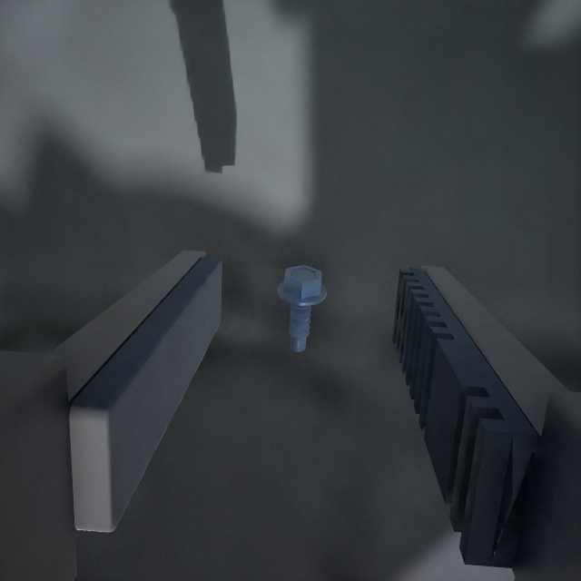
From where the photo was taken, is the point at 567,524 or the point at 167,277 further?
the point at 167,277

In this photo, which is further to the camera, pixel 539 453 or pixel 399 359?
pixel 399 359

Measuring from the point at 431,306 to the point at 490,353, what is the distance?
18 millimetres

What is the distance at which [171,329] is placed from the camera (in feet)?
0.212

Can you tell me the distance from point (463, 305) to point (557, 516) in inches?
1.52

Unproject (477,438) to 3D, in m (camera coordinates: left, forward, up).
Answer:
(-0.015, 0.047, -0.012)

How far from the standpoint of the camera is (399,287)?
94mm

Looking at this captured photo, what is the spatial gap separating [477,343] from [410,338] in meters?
0.018

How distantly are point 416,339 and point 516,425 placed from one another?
0.031 meters

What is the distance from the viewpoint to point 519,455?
44 millimetres

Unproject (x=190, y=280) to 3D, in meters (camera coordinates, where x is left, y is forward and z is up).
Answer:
(0.014, 0.082, 0.001)

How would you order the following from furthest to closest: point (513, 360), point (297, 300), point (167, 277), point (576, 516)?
point (297, 300)
point (167, 277)
point (513, 360)
point (576, 516)

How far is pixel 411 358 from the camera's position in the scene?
80 mm

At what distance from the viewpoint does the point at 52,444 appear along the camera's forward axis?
0.141 feet

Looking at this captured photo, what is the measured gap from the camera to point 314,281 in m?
0.124

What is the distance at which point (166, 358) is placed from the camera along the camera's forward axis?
0.063 metres

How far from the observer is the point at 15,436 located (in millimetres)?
37

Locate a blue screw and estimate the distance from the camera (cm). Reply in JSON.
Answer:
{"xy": [295, 288], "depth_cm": 12.4}
